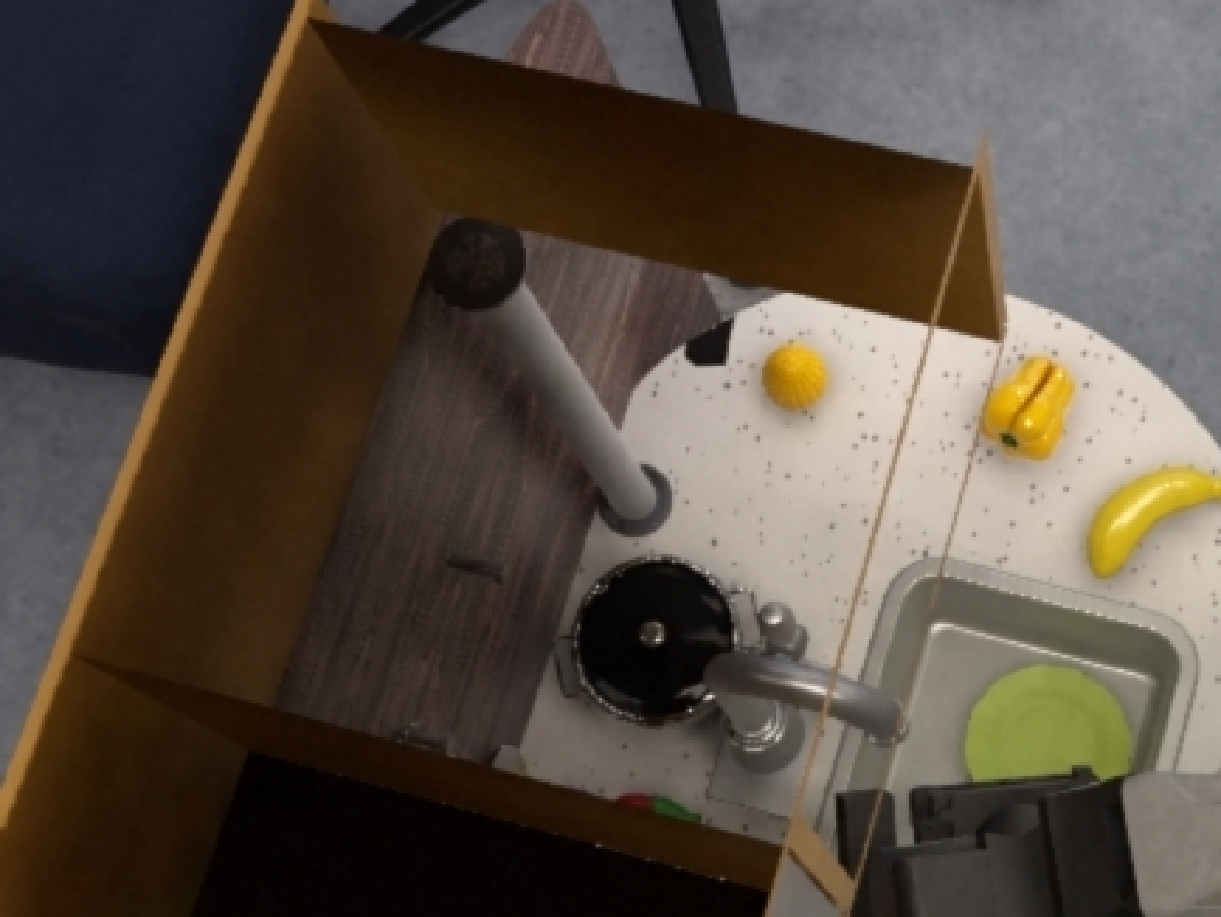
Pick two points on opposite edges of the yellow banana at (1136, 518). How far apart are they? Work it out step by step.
Physical size ≈ 8.2 cm
Endpoints: (1086, 550), (1206, 475)
Size in the image = √((1206 − 1086)² + (550 − 475)²) = 142 px
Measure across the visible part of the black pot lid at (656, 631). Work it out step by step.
Physical size ≈ 9.7 cm
Endpoints: (613, 714), (693, 562)
Size in the image = √((693 − 613)² + (714 − 562)²) = 172 px
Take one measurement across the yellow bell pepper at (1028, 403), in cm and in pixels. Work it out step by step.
Physical size ≈ 6.1 cm
Endpoints: (1014, 457), (1042, 357)
Size in the image = √((1042 − 1014)² + (457 − 357)²) = 104 px
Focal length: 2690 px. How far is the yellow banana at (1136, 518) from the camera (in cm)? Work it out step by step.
Distance = focal length × physical size ÷ size in the image = 2690 × 8.2 ÷ 142 = 155.3 cm
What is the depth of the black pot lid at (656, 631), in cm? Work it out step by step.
Distance = focal length × physical size ÷ size in the image = 2690 × 9.7 ÷ 172 = 151.7 cm
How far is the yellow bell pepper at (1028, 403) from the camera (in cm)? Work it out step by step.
Distance = focal length × physical size ÷ size in the image = 2690 × 6.1 ÷ 104 = 157.8 cm
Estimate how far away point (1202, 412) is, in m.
2.174
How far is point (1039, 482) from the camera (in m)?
1.588
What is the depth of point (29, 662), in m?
2.175
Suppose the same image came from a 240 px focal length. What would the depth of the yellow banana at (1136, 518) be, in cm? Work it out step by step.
Distance = focal length × physical size ÷ size in the image = 240 × 8.2 ÷ 142 = 13.9 cm
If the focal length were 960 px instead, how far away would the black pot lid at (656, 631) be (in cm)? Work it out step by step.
Distance = focal length × physical size ÷ size in the image = 960 × 9.7 ÷ 172 = 54.1 cm
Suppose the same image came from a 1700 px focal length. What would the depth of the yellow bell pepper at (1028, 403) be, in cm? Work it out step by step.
Distance = focal length × physical size ÷ size in the image = 1700 × 6.1 ÷ 104 = 99.7 cm
